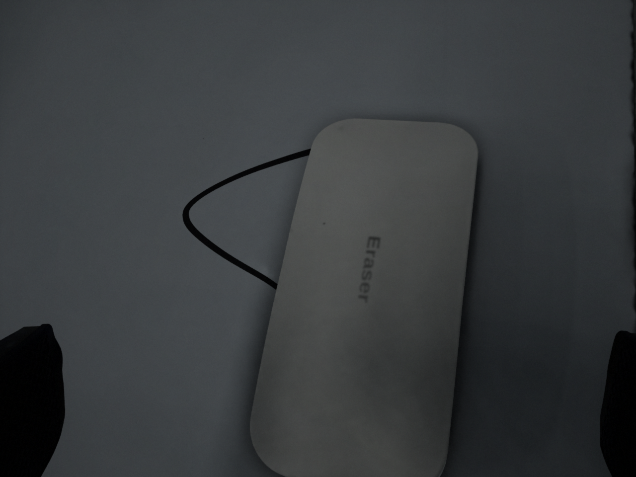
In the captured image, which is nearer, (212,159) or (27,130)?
(212,159)

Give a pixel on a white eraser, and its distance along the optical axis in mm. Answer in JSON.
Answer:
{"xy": [354, 344], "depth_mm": 197}

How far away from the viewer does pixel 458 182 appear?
218 mm

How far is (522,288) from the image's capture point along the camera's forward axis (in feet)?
0.741

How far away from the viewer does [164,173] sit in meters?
0.275

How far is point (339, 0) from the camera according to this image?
0.987 ft

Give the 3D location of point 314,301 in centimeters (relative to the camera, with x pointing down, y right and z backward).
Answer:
(2.0, -0.1, -20.6)

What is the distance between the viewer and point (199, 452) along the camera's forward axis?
0.221 meters

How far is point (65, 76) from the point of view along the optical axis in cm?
31.1

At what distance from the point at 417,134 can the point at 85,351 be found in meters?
0.148

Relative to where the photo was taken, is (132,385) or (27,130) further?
(27,130)

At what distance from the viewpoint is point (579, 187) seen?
0.783 ft

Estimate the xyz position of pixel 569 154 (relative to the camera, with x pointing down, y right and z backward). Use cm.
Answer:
(-3.2, 9.5, -24.5)

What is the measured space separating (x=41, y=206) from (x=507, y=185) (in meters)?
0.195

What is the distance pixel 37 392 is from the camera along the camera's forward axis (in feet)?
0.374

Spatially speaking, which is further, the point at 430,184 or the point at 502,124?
the point at 502,124

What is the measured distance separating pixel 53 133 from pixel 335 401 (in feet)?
0.622

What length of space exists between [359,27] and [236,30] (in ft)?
0.193
